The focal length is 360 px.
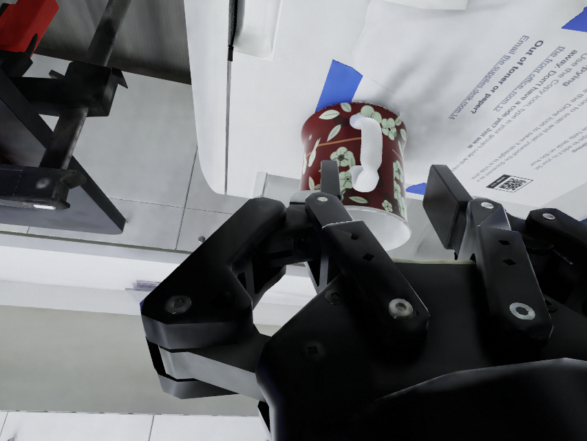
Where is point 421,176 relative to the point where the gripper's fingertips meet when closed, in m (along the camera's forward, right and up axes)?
(0.198, 0.091, 0.027)

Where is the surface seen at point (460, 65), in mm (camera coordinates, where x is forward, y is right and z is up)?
(237, 112, 104)

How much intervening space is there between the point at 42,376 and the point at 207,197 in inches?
41.49

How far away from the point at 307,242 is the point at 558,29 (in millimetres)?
210

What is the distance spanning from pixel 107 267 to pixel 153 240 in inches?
9.00

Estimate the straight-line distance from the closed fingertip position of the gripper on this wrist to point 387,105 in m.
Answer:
0.14

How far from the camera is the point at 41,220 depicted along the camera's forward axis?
0.44 m

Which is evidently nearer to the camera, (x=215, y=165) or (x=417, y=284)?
(x=417, y=284)

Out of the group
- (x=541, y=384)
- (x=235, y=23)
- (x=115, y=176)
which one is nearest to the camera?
(x=541, y=384)

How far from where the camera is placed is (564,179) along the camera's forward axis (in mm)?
348

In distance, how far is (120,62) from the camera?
1590mm

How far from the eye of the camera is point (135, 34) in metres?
1.45

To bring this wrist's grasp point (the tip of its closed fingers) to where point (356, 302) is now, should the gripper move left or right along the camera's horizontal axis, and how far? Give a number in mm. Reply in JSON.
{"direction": "left", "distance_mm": 26}

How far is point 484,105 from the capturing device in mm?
267

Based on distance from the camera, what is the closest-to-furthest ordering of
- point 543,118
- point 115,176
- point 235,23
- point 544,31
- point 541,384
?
point 541,384
point 544,31
point 235,23
point 543,118
point 115,176

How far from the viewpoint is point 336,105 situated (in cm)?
27.9

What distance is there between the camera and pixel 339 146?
0.871ft

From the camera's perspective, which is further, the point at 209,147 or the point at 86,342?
the point at 86,342

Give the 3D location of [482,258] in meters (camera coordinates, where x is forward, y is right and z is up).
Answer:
(0.090, 0.048, -0.010)

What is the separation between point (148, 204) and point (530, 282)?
1.36m

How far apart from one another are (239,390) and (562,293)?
10.7 cm

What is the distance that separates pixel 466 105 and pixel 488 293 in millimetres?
235

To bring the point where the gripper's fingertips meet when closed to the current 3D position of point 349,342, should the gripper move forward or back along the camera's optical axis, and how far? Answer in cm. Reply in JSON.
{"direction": "back", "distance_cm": 9.4}

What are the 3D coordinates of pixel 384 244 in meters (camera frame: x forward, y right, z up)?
(0.304, 0.077, -0.020)

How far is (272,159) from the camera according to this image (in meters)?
0.36

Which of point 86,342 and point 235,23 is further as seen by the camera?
point 86,342

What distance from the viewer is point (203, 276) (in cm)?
8.9
